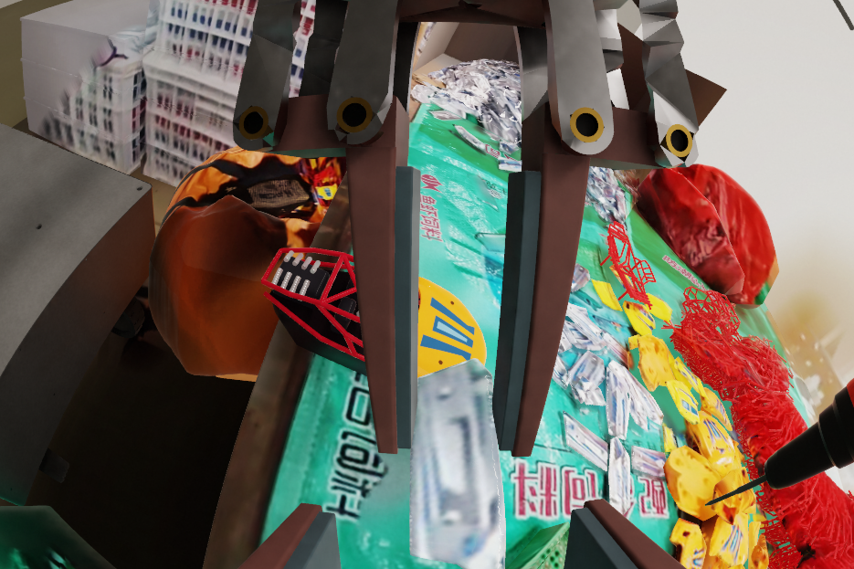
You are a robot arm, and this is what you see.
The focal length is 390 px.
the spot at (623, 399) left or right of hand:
Right.
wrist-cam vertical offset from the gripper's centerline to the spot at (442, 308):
5 cm up.
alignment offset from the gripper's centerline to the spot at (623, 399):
15 cm right, 2 cm down.
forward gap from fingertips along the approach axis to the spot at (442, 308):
14 cm.
